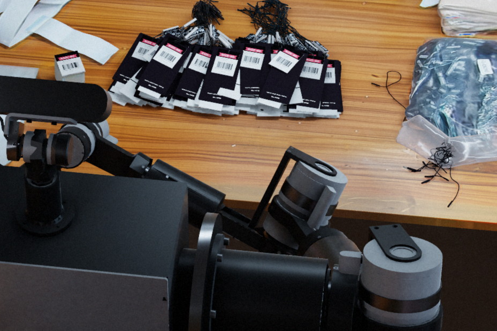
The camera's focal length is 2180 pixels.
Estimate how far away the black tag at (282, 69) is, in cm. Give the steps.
Actual size: about 4.9 cm
Opposite edges: (271, 67), (300, 74)
Apparent size = sqrt((300 - 271)^2 + (74 - 67)^2) = 30 px
Distance from the camera = focal length * actual size / apparent size = 2180 * 4.9 / 30 = 356.1 cm
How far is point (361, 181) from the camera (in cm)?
337.1
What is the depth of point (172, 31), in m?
3.573
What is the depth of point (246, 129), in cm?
345.5
